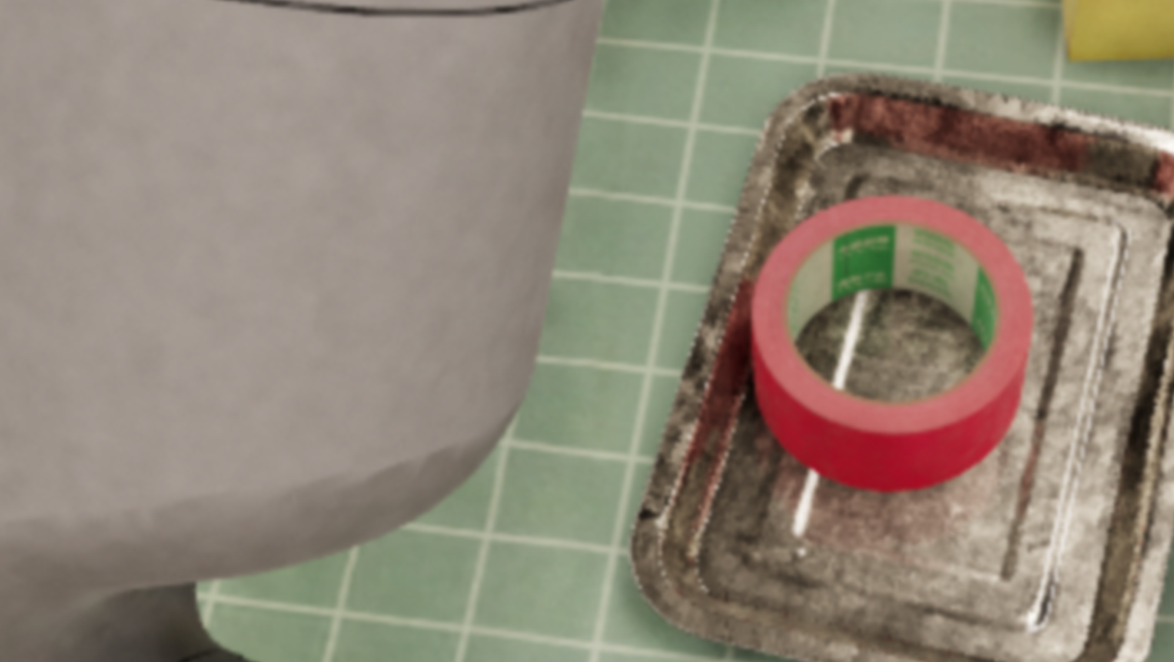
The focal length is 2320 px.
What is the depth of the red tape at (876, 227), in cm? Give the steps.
True span ≈ 11.0 cm
Edges: (892, 197), (892, 491)
Apparent span = 491 − 197 = 294 px
Distance from the camera = focal length × true span ÷ apparent span = 2320 × 11.0 ÷ 294 = 86.8 cm
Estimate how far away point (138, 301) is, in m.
0.31
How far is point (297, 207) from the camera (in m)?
0.31
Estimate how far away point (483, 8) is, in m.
0.31
